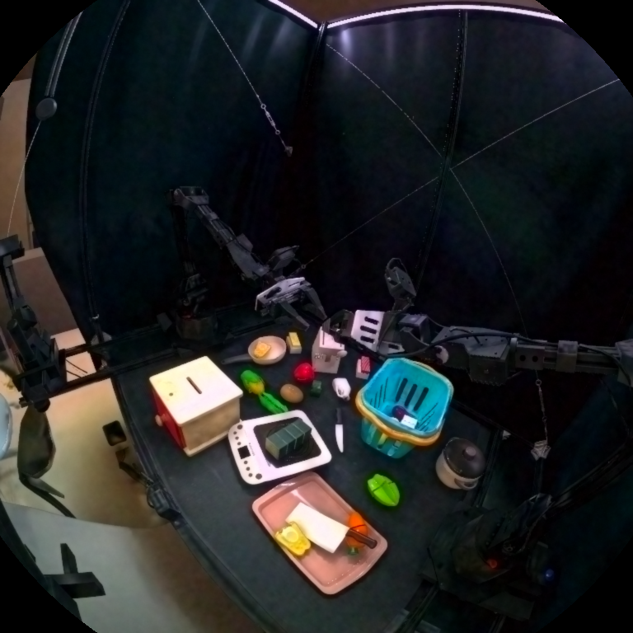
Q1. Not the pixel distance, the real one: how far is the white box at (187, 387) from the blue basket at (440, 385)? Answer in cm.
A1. 59.4cm.

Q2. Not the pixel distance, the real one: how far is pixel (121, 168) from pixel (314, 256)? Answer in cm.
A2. 72.7cm.

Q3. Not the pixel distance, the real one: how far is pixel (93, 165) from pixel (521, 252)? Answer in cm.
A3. 113.6cm.

